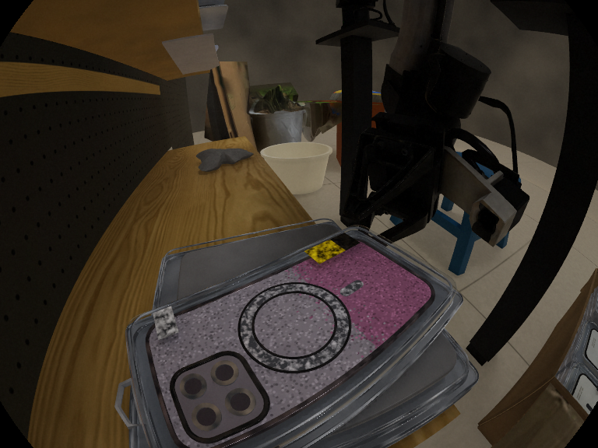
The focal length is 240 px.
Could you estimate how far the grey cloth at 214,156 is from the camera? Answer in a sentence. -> It's about 46.8 centimeters away.
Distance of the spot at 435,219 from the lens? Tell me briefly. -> Roughly 49.3 centimeters.
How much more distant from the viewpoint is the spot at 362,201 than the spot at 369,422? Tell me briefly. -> Roughly 7.4 centimeters farther from the camera.
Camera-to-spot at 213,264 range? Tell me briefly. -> Looks like 19.2 centimeters.
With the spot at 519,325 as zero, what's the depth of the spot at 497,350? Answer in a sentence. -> It's 3.3 centimeters deeper.
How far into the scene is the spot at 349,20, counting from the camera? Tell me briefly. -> About 37.6 centimeters.
